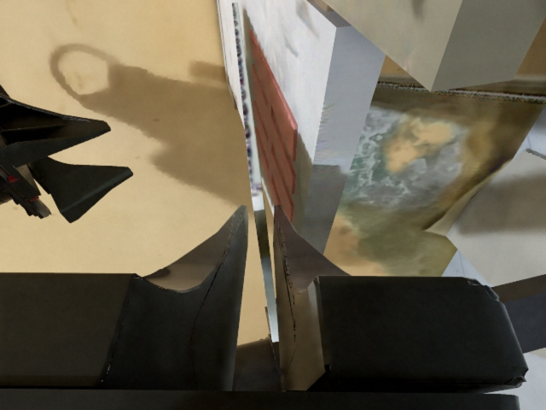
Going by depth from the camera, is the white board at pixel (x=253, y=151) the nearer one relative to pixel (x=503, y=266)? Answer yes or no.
Yes.
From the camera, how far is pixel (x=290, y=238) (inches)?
4.1 in.
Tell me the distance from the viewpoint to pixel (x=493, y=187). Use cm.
80.8 cm.
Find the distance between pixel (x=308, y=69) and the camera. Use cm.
12.9 cm.
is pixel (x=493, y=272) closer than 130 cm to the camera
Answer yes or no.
Yes.
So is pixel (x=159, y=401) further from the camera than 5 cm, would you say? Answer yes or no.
No.
